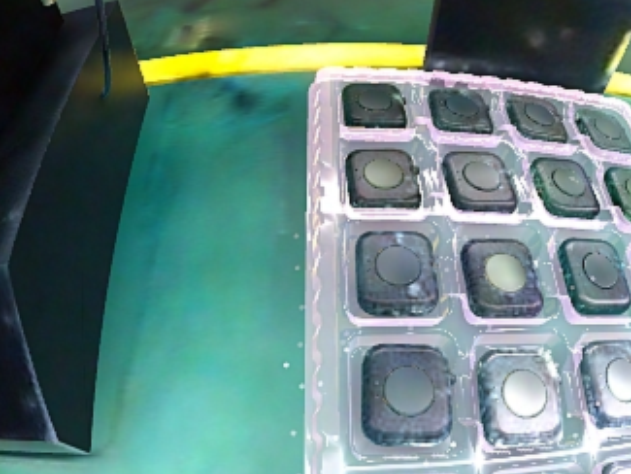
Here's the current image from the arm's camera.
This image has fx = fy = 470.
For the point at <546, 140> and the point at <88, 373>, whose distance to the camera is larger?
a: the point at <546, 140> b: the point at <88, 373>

a

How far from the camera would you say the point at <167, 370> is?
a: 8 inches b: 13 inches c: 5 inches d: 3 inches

a

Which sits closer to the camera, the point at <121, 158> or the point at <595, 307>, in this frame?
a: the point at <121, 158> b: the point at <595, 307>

b

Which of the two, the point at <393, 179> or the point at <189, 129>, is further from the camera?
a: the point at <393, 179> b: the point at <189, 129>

b

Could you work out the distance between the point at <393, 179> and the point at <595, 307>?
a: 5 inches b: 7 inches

a

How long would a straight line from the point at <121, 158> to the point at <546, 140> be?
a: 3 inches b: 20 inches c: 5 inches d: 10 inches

d

